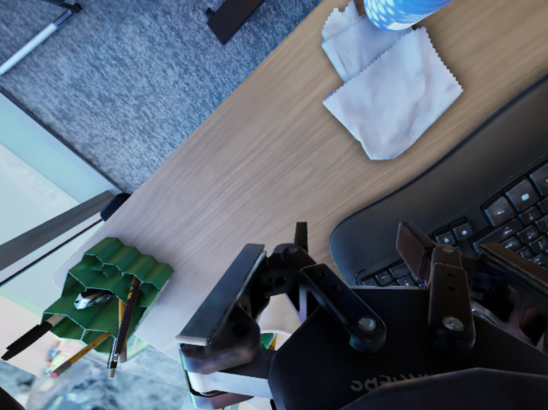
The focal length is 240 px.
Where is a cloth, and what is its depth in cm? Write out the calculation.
Pixel: (417, 86)
Edges: (330, 14), (427, 128)
Apparent span = √((427 - 330)² + (128 - 14)²) = 150 px
True span ≈ 14.0 cm
Depth = focal length · true span / apparent span = 240 · 14.0 / 150 = 22.4 cm
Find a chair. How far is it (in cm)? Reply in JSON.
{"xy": [70, 9], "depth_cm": 77.9}
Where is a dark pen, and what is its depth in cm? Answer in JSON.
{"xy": [127, 322], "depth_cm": 30.7}
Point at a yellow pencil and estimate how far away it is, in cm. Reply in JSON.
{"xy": [101, 337], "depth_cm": 31.0}
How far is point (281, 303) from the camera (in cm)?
31.7
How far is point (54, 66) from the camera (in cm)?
89.1
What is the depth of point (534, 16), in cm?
21.1
